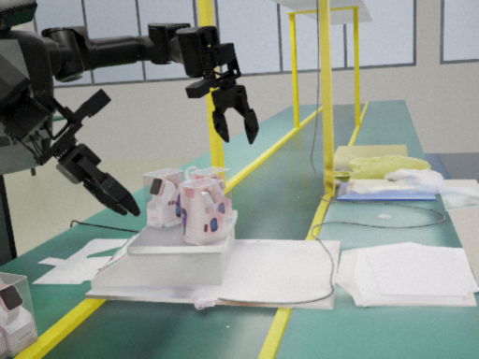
The boxed watch at column 210, row 211 is roughly 102 millimeters across.
From the lens, the white bag at column 401, row 176 is about 1913 millimeters away.
In this image, the depth of the white board at column 243, row 280 is roughly 1188 millimeters.
Taking its longest dimension, the boxed watch at column 210, row 211 measures about 151 millimeters.
The distance from the white bag at column 401, row 176 to the white board at column 243, row 280 is 963 millimeters.
